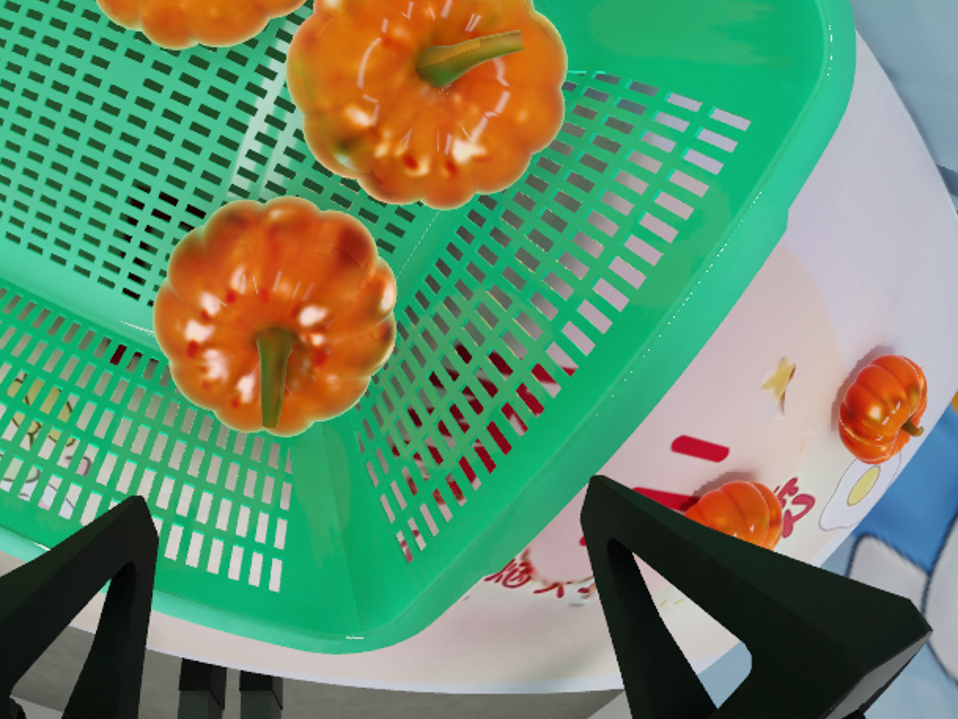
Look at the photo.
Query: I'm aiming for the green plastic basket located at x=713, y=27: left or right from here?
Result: Right.
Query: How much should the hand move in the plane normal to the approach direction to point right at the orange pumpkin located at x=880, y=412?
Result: Right by 13.5 in; down by 2.9 in.
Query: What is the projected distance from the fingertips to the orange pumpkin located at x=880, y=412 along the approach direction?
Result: 3.9 in.
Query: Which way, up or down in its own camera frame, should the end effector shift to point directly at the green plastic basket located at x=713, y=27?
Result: Up.
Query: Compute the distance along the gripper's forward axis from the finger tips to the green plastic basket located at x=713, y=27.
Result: 2.0 in.
